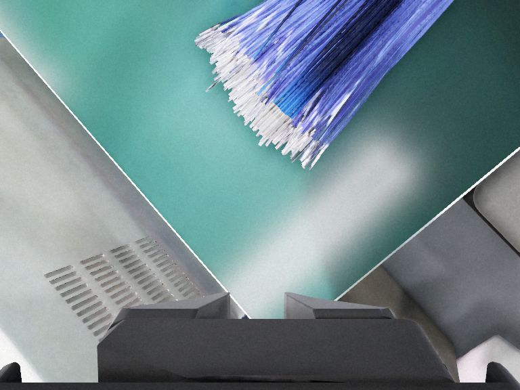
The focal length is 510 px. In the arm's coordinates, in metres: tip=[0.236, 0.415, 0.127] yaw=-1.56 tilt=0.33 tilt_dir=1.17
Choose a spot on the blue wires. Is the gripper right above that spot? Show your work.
Blue wires: at (251, 14)
Where the gripper would land: (322, 240)
Error right in the image ~ -0.045 m
Error up in the image ~ 0.142 m
Image right, in the arm's axes = (cos(yaw), sin(yaw)) = (cos(-1.56), sin(-1.56)) = (0.011, -1.000)
Image up, in the arm's axes = (-sin(yaw), cos(yaw)) = (1.000, 0.011)
Move = error right * image right + error up * image up = -0.045 * (0.011, -1.000) + 0.142 * (1.000, 0.011) = (0.142, 0.047) m
New position = tip + move = (0.236, 0.415) + (0.142, 0.047) = (0.378, 0.462) m
Length of the move = sqrt(0.142**2 + 0.047**2) = 0.150 m
Lined up (within 0.02 m)? 0.150 >= 0.02, so no
